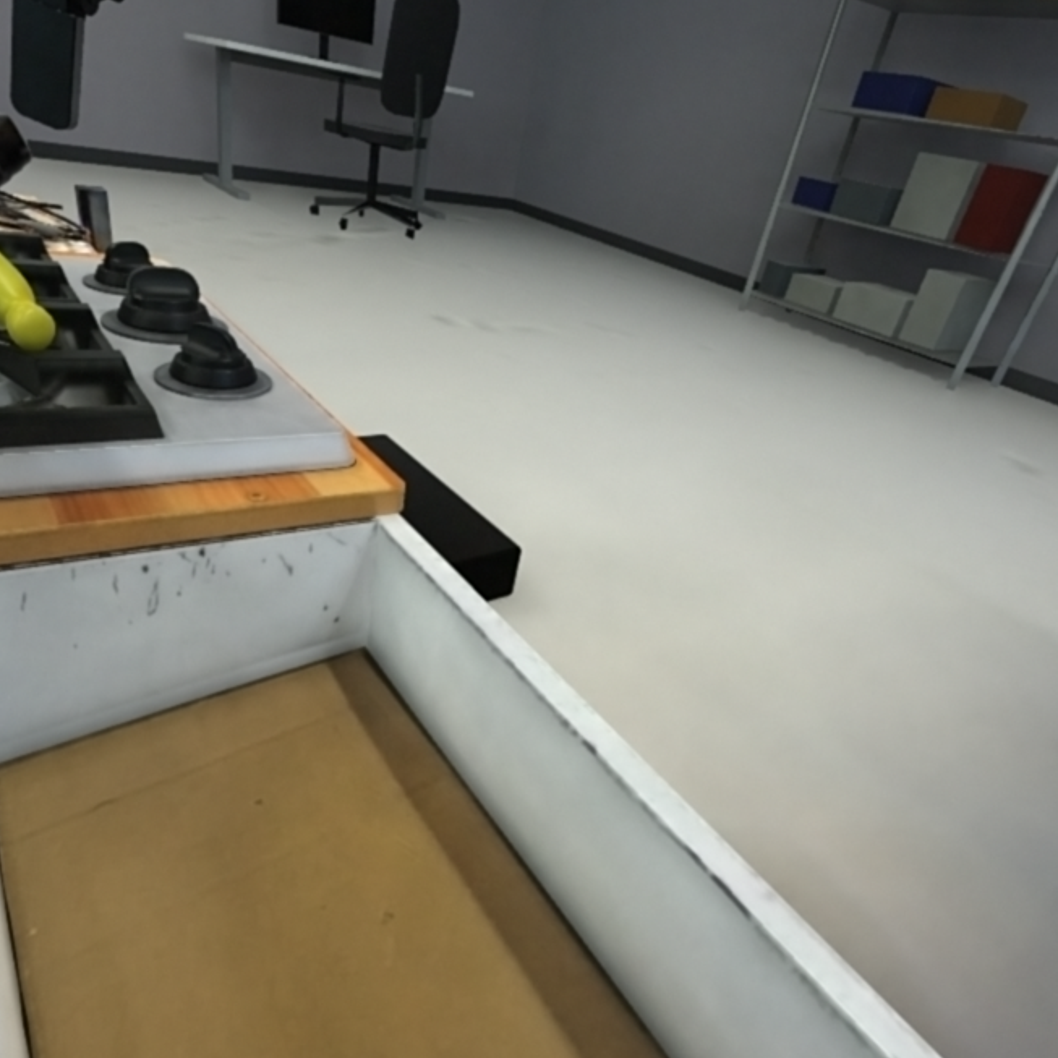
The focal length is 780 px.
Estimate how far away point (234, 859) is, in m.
0.265
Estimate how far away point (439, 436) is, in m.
1.912
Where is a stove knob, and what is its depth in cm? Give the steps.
Location: (195, 360)
Edge pixels: (205, 388), (231, 335)
Size in the image = sqrt((231 - 205)^2 + (388 - 335)^2) = 59 px
Actual size ≈ 2.5 cm
Depth = focal length * actual size / size in the image = 780 * 2.5 / 59 = 33.1 cm
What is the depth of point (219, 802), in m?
0.282
